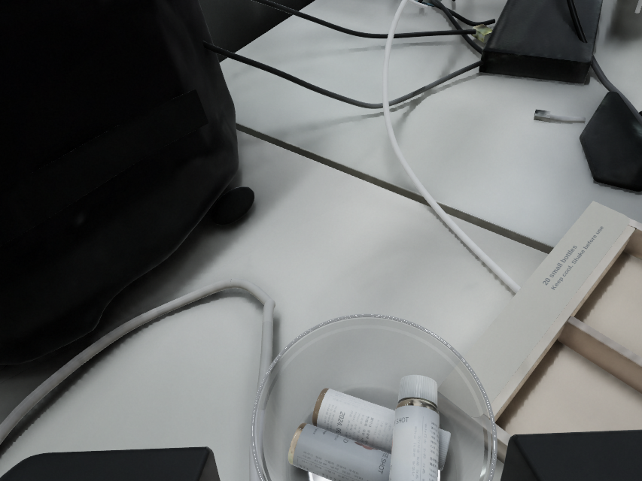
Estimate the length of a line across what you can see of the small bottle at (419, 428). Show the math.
Actual span ≈ 2.3 cm
Edge pixels: (393, 427), (438, 429)
Apparent span = √((438 - 393)² + (429 - 427)²) = 45 px
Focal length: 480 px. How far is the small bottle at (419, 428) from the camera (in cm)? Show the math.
Depth = focal length · actual span / apparent span = 480 · 2.3 / 45 = 24.5 cm
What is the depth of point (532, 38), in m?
0.548
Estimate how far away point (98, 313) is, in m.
0.352
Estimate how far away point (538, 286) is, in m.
0.312
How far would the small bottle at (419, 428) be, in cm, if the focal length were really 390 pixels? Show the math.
Depth = focal length · actual span / apparent span = 390 · 2.3 / 45 = 19.9 cm
